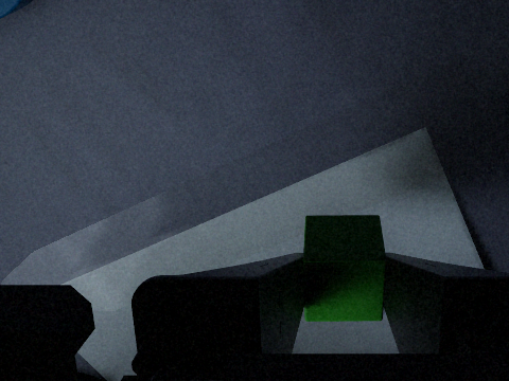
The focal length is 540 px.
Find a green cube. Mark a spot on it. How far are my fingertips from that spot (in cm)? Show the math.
Where the fingertips would meet: pixel (348, 262), depth: about 19.5 cm
Green cube: pixel (346, 264), depth: about 17.1 cm
Forward = object depth - fingertip depth = 17.1 - 19.5 = -2.4 cm
Right of the fingertips: about -0.1 cm
Down from the fingertips: about -0.3 cm
Total distance = sqrt(forward^2 + right^2 + down^2) = sqrt((-2.4)^2 + (-0.1)^2 + (-0.3)^2) = 2.4 cm
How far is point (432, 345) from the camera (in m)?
0.130
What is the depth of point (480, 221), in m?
0.237
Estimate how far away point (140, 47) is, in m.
0.196
